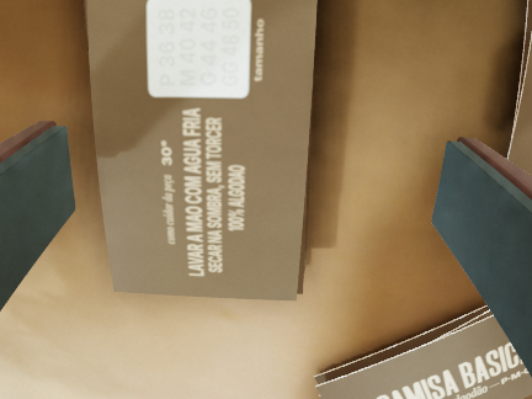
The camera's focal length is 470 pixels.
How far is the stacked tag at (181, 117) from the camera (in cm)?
10.8
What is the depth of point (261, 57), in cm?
9.7
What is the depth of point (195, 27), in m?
0.094
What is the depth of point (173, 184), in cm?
11.1
